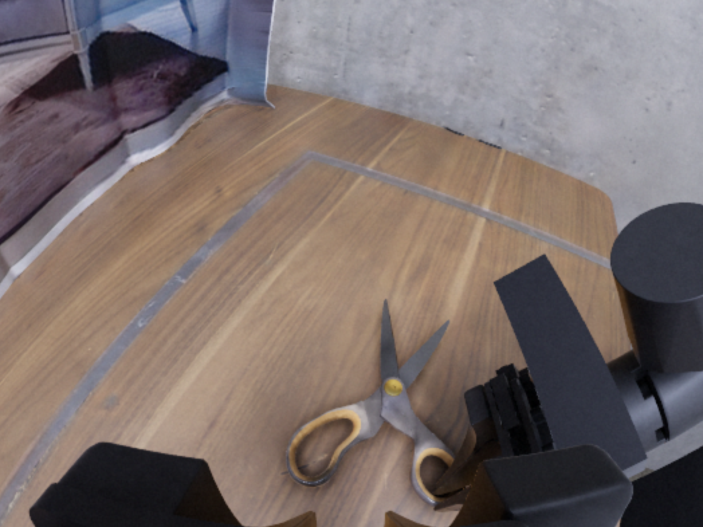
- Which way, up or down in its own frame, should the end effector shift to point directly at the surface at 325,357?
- down
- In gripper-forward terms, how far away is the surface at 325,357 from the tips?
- about 190 millimeters
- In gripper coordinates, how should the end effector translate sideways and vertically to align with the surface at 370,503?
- right 13 millimeters and down 90 millimeters
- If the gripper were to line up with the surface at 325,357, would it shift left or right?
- left
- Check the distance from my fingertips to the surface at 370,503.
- about 128 millimeters
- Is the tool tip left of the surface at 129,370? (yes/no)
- no
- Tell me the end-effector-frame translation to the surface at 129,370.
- left 196 millimeters, down 23 millimeters and forward 155 millimeters
